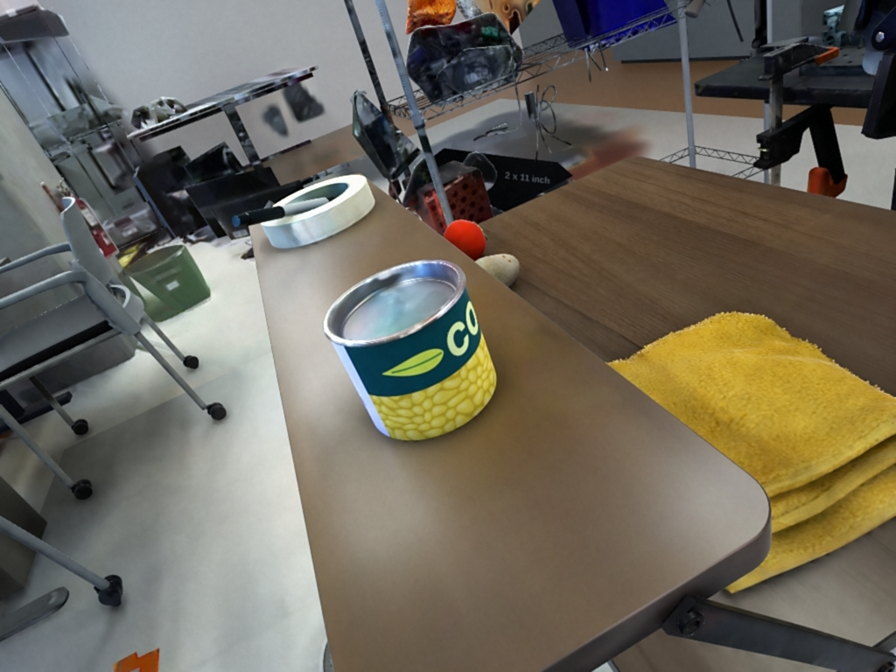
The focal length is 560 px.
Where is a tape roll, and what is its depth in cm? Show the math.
Location: (348, 205)
Endpoints: (266, 234), (369, 189)
Size in the image = √((369 - 266)² + (234 - 189)²) = 112 px
Actual size ≈ 10.9 cm
Distance from the camera = focal length · actual size / size in the image = 560 · 10.9 / 112 = 54.5 cm
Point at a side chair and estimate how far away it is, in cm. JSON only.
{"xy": [91, 266], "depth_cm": 167.7}
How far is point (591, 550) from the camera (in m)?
0.18
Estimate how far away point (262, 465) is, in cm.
166.7
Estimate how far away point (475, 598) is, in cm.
17.8
